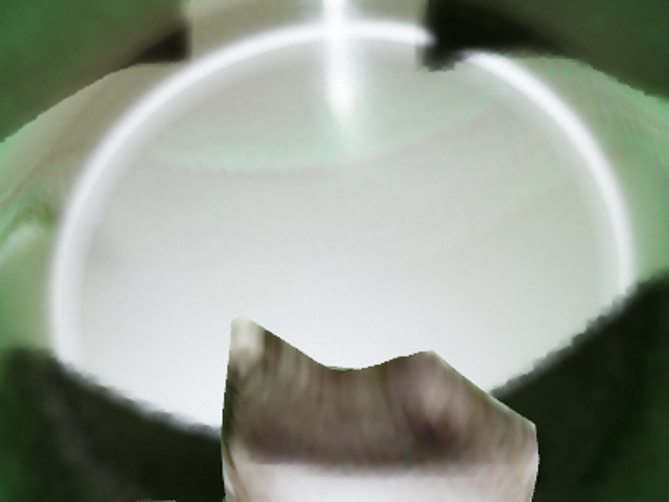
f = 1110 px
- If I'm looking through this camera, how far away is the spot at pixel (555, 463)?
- Its depth is about 8.1 inches.
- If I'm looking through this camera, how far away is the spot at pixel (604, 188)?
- Its depth is about 7.8 inches.
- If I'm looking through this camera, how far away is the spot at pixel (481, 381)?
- Its depth is about 8.0 inches.
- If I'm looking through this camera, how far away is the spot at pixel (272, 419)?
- Its depth is about 3.7 inches.
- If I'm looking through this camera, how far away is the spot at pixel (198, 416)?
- Its depth is about 7.9 inches.
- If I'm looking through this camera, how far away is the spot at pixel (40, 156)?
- Its depth is about 7.1 inches.
